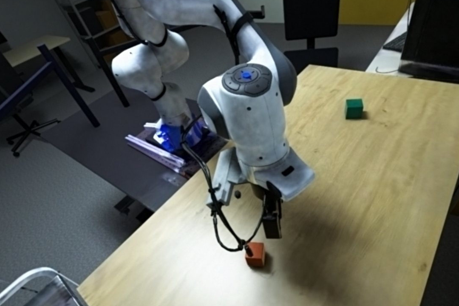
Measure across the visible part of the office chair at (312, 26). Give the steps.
Real size: about 43.5 cm
Opposite edges: (284, 27), (337, 26)
Size in pixels = sqrt((337 - 284)^2 + (27 - 26)^2) = 53 px
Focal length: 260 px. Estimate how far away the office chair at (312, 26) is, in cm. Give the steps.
Depth = focal length * real size / size in pixels = 260 * 43.5 / 53 = 213.4 cm
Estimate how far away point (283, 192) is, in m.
0.38
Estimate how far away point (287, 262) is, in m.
0.59
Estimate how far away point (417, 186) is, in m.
0.66
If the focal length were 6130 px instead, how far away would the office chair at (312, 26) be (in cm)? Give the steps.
Depth = focal length * real size / size in pixels = 6130 * 43.5 / 53 = 5031.2 cm
